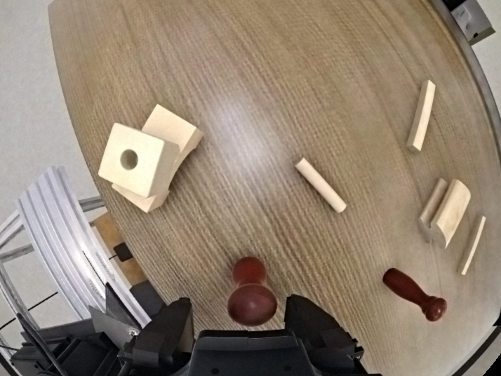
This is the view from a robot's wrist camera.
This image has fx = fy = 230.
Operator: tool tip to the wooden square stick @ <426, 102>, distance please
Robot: Approximately 21.6 cm.
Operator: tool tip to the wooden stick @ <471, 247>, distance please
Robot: Approximately 26.2 cm.
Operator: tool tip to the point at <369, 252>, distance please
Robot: Approximately 11.7 cm.
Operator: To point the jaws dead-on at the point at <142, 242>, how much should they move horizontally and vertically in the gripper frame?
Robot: 7.3 cm left, then 2.5 cm up.
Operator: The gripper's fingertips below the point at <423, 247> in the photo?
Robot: Yes.
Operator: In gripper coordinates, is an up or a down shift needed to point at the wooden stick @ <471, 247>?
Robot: Down.
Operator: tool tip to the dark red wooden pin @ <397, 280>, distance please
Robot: Approximately 13.1 cm.
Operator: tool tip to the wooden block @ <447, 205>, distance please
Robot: Approximately 17.9 cm.
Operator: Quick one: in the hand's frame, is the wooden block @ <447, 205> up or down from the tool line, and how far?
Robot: 4.8 cm up.
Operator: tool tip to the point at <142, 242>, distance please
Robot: Approximately 9.3 cm.
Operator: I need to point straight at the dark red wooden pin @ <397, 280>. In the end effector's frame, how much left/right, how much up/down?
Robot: 12.7 cm right, then 1.1 cm down.
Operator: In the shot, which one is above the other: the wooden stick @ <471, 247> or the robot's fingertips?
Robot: The wooden stick @ <471, 247>.
